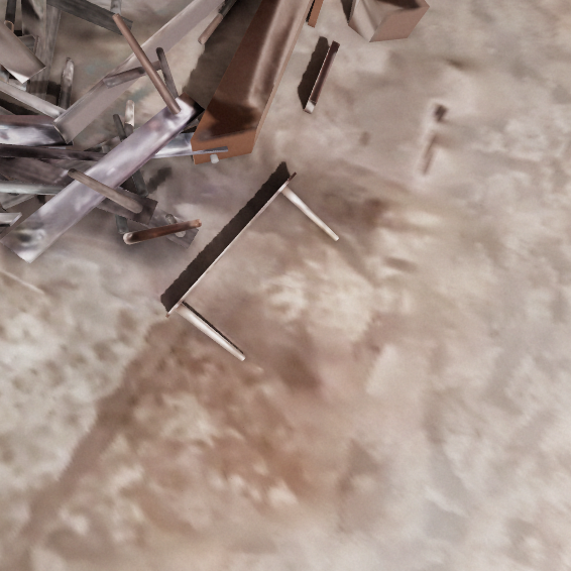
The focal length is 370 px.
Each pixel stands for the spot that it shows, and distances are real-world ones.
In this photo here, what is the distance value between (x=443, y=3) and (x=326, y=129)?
0.429 metres

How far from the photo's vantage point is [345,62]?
2.404 ft

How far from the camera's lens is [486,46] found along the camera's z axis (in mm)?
792

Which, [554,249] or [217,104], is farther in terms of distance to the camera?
[554,249]

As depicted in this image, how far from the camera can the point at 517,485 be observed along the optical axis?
2.557 feet

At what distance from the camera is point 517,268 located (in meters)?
0.792

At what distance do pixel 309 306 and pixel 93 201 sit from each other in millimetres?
398

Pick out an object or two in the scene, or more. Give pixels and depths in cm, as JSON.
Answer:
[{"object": "brownish-pink angular scrap", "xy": [403, 8], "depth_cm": 65.5}]

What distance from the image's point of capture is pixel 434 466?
75.1 cm

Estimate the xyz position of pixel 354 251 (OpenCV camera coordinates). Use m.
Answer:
(0.142, -0.070, 0.727)

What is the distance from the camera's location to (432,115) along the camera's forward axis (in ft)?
2.501

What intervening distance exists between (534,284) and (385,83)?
0.563 meters

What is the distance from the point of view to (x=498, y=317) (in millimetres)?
781

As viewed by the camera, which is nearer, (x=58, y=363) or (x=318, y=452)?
(x=58, y=363)

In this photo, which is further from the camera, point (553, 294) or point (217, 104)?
point (553, 294)

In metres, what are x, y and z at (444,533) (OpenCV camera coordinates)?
(0.328, 0.504, 0.752)

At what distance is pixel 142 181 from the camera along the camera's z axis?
1.876 feet

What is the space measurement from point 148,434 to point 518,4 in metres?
1.243
